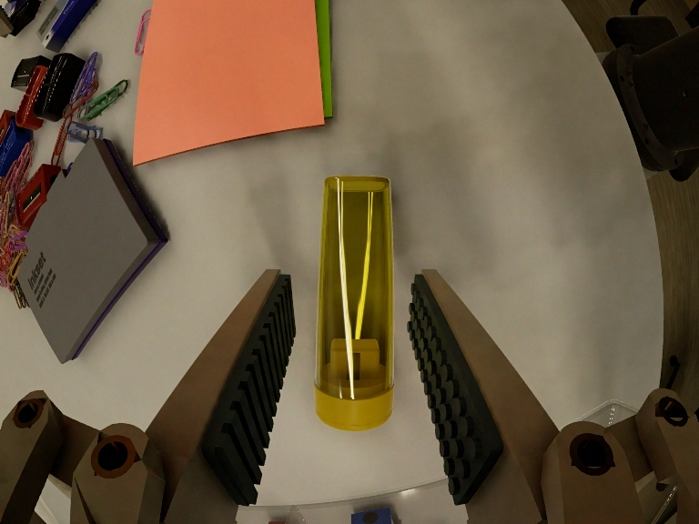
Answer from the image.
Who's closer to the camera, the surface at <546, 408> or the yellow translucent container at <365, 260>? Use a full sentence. Between the surface at <546, 408> and the yellow translucent container at <365, 260>, the one more in the foreground is the yellow translucent container at <365, 260>.
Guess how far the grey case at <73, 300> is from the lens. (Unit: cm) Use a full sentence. From the viewpoint of this photo, the grey case at <73, 300> is 9.2cm away.
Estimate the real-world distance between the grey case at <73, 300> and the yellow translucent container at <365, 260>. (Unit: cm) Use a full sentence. The segment joining the grey case at <73, 300> and the yellow translucent container at <365, 260> has a length of 12.6cm.
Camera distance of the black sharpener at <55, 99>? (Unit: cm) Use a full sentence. The black sharpener at <55, 99> lies at roughly 8.3cm from the camera.
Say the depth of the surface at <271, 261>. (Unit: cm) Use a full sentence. The distance from the camera to the surface at <271, 261> is 10.3cm.
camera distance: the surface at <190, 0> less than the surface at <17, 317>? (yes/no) yes
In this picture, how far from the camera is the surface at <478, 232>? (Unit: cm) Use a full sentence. The z-distance from the camera to the surface at <478, 232> is 10.1cm.
